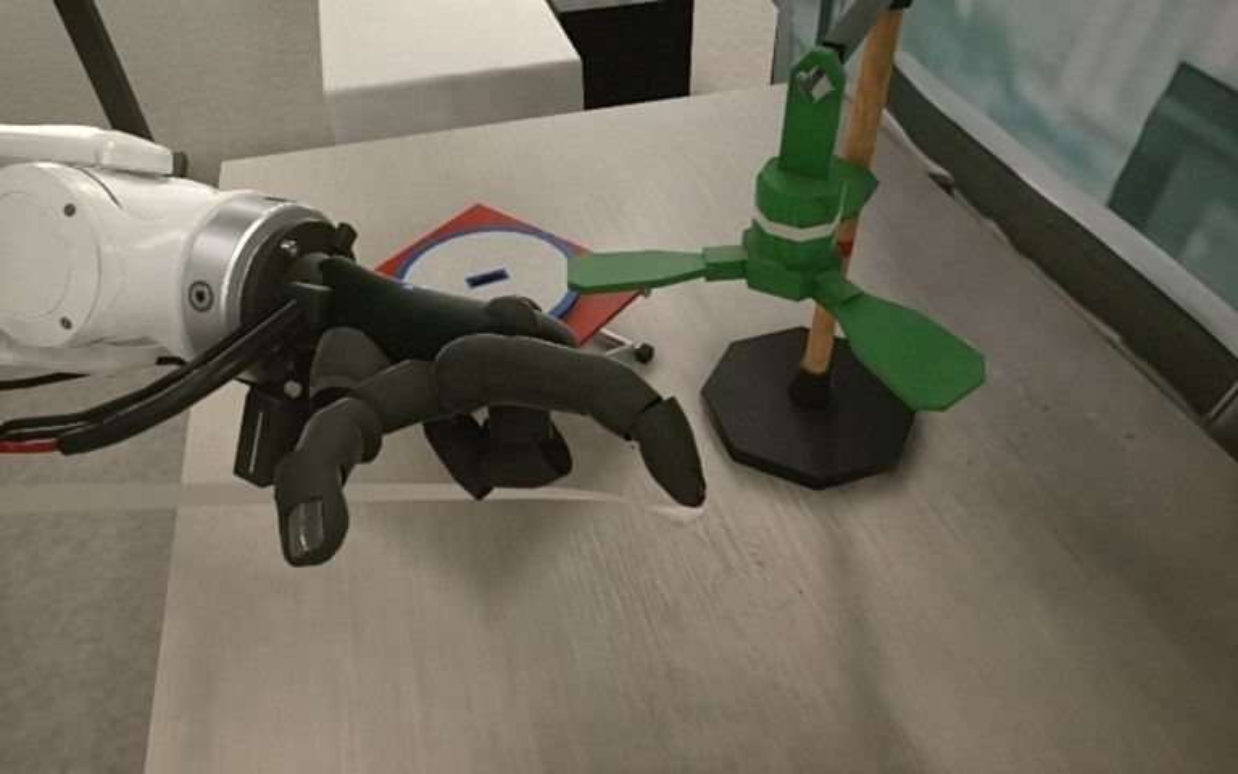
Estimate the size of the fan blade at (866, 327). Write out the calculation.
Actual size ≈ 8.3 cm
Endpoints: (811, 290), (967, 395)
Size in pixels = √((967 − 811)² + (395 − 290)²) = 188 px
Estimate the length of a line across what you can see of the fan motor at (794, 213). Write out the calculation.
Actual size ≈ 10.3 cm
Endpoints: (789, 299), (804, 55)
Size in pixels = √((804 − 789)² + (299 − 55)²) = 244 px
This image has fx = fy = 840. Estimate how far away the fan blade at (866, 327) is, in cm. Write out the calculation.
Distance = focal length × actual size ÷ size in pixels = 840 × 8.3 ÷ 188 = 37.1 cm
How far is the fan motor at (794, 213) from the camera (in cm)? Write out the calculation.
Distance = focal length × actual size ÷ size in pixels = 840 × 10.3 ÷ 244 = 35.5 cm
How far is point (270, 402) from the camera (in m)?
0.355
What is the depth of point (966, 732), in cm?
44.2
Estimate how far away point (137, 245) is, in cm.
33.5
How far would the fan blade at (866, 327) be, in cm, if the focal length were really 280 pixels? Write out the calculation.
Distance = focal length × actual size ÷ size in pixels = 280 × 8.3 ÷ 188 = 12.4 cm
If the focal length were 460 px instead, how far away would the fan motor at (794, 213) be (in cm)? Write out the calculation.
Distance = focal length × actual size ÷ size in pixels = 460 × 10.3 ÷ 244 = 19.4 cm
